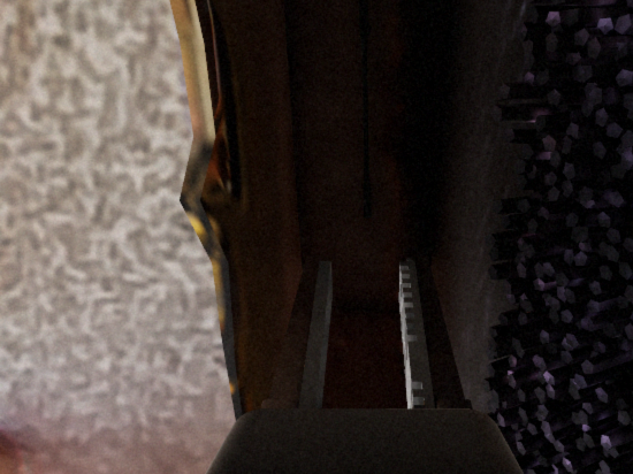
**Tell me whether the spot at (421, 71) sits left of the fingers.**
No.

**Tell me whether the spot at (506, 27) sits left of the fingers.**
No.

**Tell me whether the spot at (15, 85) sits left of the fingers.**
Yes.

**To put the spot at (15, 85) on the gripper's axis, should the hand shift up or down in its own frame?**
Up.

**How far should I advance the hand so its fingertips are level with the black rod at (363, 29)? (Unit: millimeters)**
Approx. 148 millimeters.

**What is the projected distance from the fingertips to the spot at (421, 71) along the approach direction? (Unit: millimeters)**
Approx. 151 millimeters.

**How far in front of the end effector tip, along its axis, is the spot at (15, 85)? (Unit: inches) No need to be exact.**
Approx. 6 inches.

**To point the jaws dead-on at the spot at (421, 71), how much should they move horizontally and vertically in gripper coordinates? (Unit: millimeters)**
Right by 26 millimeters, up by 20 millimeters.

